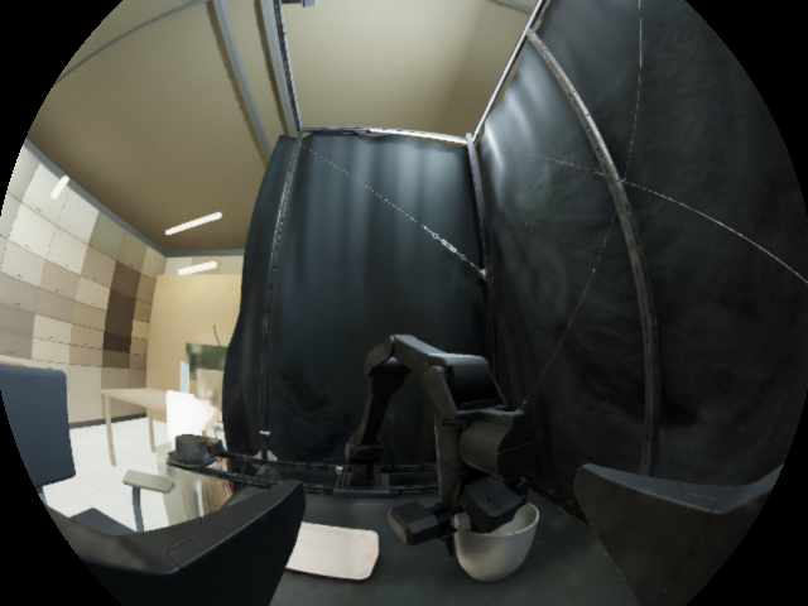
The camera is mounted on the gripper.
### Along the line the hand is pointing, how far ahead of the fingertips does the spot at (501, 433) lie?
Around 159 mm to go.

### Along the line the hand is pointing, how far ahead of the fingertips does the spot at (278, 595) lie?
Around 150 mm to go.

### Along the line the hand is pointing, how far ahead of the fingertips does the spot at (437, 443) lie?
Around 239 mm to go.

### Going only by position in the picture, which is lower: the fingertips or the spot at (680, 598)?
The spot at (680, 598) is lower in the picture.

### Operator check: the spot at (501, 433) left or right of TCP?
Right for the spot at (501, 433).

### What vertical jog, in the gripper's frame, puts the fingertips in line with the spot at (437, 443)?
It's 99 mm down.

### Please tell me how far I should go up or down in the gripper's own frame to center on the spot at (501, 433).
It's 54 mm down in the gripper's frame.

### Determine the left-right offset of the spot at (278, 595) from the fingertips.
183 mm to the left, roughly.

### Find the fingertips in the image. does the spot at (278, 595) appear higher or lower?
The spot at (278, 595) is lower in the image.

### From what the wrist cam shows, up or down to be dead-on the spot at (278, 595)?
Should be down.

